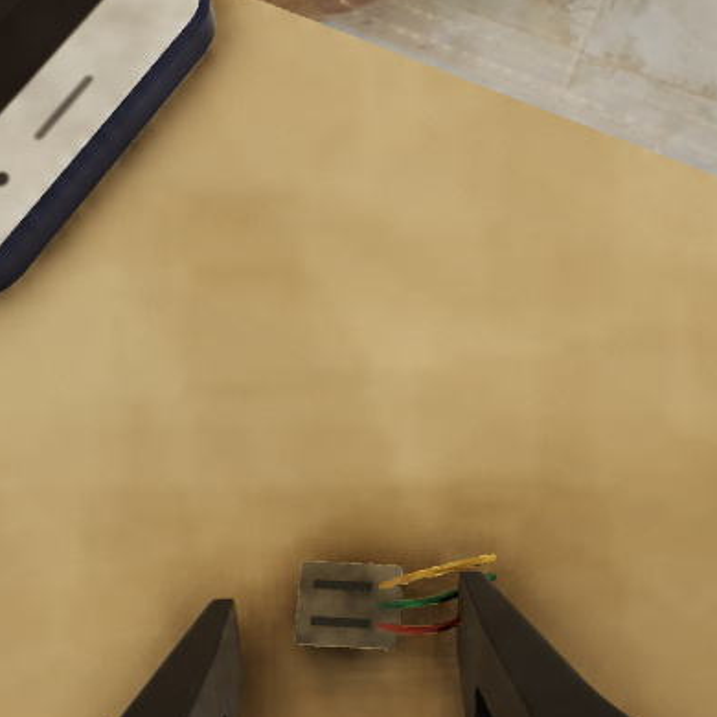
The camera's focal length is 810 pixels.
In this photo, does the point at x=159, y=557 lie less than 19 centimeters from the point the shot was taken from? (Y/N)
Y
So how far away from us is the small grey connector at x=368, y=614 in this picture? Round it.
11 centimeters
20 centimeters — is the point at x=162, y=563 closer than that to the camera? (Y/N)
Y
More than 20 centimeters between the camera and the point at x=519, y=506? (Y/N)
N
